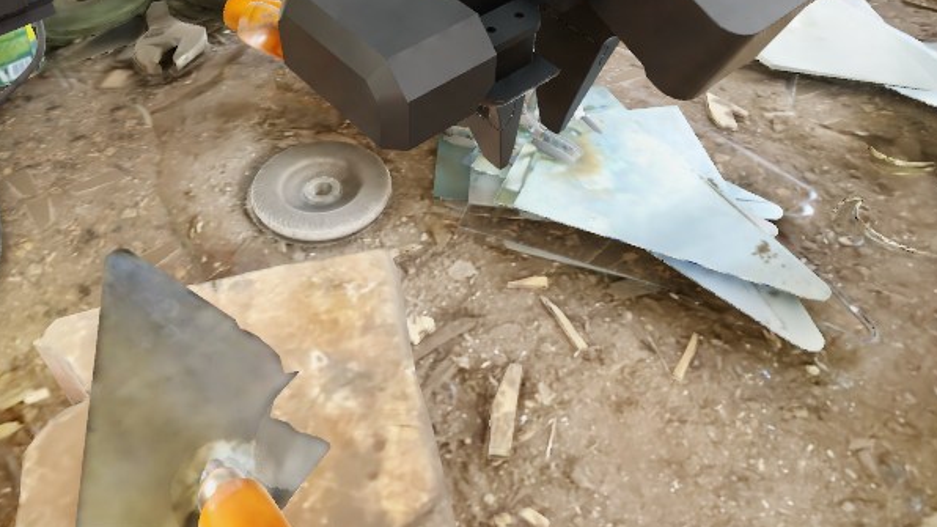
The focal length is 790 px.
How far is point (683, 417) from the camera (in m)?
0.422
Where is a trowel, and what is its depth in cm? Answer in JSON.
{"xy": [599, 199], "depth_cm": 48.7}
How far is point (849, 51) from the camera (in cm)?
62.9
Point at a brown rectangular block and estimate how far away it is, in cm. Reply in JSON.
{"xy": [354, 316], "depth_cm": 39.2}
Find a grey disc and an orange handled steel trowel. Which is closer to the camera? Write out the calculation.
Grey disc: at (299, 181), depth: about 55.4 cm
Orange handled steel trowel: at (195, 453), depth: about 34.3 cm
Compare the depths: 34.3 < 55.4
Closer: orange handled steel trowel
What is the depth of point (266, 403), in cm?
35.9
